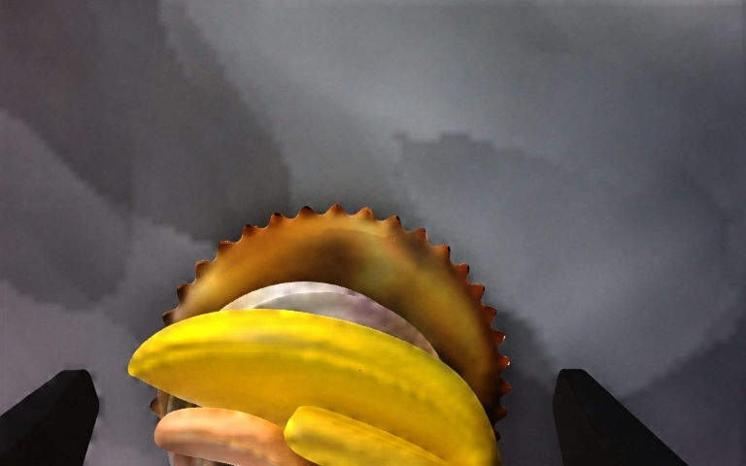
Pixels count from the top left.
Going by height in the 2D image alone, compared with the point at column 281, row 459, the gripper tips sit higher.
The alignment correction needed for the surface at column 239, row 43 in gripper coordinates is 0.022 m to the left and 0.049 m up.
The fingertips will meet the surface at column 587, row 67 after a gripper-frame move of 0.059 m to the right, 0.044 m up and 0.059 m forward.
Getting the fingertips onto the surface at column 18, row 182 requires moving 0.076 m to the left, 0.019 m up and 0.048 m forward.
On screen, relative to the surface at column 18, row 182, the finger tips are lower.
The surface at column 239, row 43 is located 0.081 m from the end effector's fingertips.
